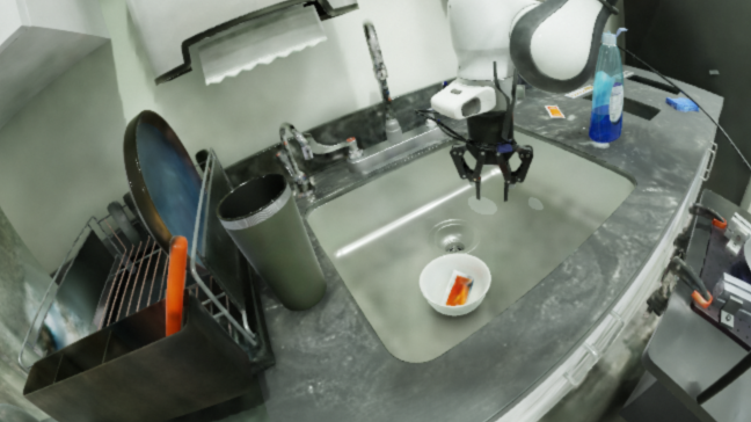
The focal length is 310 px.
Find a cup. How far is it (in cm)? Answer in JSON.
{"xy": [263, 211], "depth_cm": 29.1}
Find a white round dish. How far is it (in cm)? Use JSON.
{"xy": [464, 263], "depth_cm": 52.7}
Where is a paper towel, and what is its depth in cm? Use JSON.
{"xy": [226, 63], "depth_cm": 40.1}
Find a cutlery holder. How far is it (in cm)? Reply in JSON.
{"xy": [128, 395], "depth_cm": 19.8}
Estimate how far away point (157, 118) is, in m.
0.32
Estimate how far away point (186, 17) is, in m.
0.31
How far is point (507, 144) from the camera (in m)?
0.42
